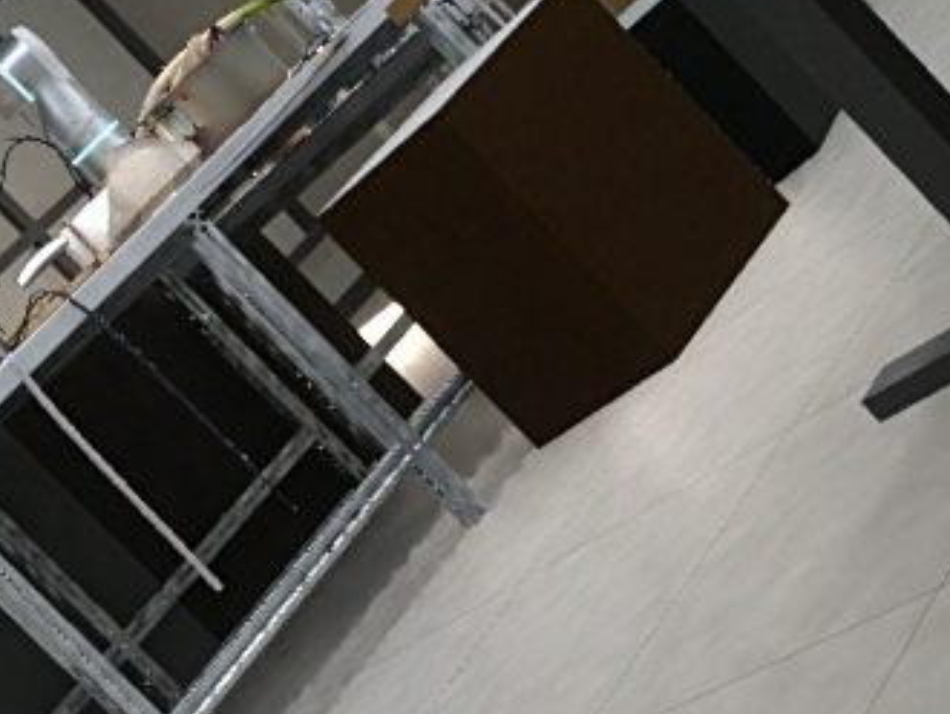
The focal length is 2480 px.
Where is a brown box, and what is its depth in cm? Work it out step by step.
Location: (545, 142)
Edge pixels: (437, 89), (684, 347)
Apparent size = sqrt((684 - 437)^2 + (347 - 89)^2) = 357 px
True size ≈ 58.2 cm
Depth = focal length * true size / apparent size = 2480 * 58.2 / 357 = 404.3 cm
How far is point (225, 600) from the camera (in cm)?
535.1
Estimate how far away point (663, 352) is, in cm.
396.3
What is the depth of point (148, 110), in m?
4.48
